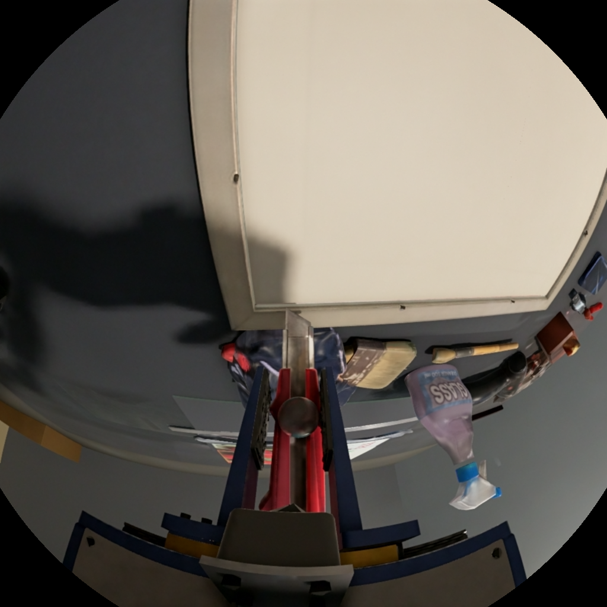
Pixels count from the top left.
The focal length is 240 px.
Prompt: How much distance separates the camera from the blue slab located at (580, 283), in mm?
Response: approximately 197mm

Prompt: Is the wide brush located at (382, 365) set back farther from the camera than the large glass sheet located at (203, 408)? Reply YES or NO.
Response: NO

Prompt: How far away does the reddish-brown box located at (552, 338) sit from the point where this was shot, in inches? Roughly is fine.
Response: approximately 10in

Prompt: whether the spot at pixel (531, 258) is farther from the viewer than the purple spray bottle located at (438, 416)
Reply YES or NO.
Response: NO

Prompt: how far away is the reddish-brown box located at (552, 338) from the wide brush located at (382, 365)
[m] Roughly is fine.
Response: approximately 0.34m

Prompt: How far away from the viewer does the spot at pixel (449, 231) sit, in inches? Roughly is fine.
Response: approximately 5in

